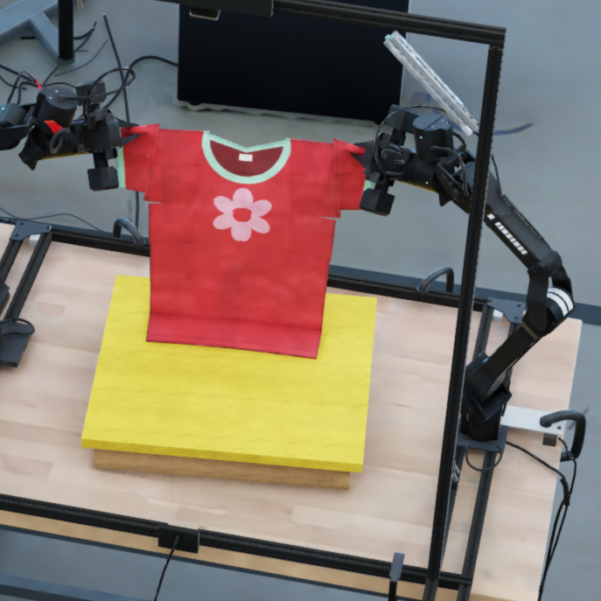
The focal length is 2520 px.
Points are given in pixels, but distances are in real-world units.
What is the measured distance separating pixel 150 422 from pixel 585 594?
1.302 meters

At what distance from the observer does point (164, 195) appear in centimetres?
442.5

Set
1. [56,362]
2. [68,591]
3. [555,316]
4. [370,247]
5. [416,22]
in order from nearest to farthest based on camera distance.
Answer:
[416,22] → [555,316] → [56,362] → [68,591] → [370,247]

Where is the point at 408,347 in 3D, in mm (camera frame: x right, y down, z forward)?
(201, 88, 4664)

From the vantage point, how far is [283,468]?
14.225 feet

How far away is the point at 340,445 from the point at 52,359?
603mm

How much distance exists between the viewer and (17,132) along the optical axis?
4.196 metres

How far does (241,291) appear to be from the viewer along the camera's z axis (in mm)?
4523

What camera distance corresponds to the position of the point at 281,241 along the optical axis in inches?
175.60

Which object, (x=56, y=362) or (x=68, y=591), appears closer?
(x=56, y=362)

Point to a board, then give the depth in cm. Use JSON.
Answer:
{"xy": [137, 395], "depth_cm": 439.6}

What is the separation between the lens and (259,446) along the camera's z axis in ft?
14.142

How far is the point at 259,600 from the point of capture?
16.992 ft

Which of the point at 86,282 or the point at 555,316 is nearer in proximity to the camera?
the point at 555,316

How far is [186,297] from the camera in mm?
4536

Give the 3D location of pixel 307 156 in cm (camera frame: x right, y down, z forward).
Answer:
(1.2, -25.1, 437.6)

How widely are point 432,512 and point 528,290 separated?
1.437 ft

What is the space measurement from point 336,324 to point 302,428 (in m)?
0.293
